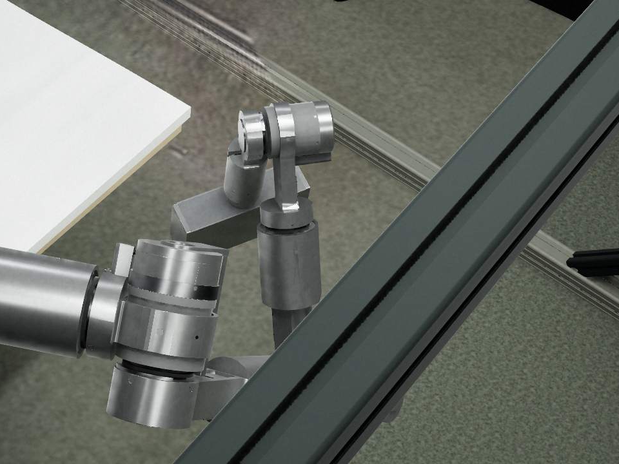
pixel column 550, row 150 vs pixel column 471, row 426 nearer: pixel column 550, row 150
further back: pixel column 583, row 452 or pixel column 62, row 206: pixel column 583, row 452
sensor-to-pixel column 374, row 4 distance: 12.3 ft
distance camera to pixel column 304, row 225: 6.3 ft
